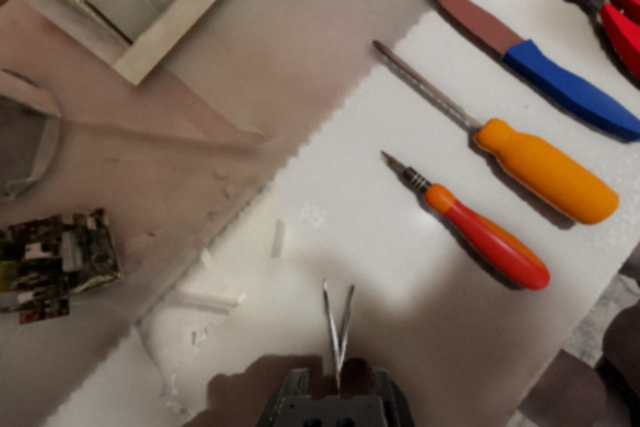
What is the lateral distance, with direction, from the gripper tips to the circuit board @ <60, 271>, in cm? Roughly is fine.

left: 19 centimetres

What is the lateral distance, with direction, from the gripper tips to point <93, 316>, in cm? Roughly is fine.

left: 16 centimetres

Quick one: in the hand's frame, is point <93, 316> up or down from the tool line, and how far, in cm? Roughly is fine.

up: 3 centimetres

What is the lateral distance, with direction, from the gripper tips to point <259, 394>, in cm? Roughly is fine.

left: 5 centimetres

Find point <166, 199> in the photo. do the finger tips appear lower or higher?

lower

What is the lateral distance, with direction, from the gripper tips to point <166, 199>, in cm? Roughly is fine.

left: 12 centimetres

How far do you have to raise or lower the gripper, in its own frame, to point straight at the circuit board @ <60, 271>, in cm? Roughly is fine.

up: 6 centimetres

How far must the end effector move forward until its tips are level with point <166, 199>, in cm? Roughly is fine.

2 centimetres

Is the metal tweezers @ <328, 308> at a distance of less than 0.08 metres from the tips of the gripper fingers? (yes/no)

yes

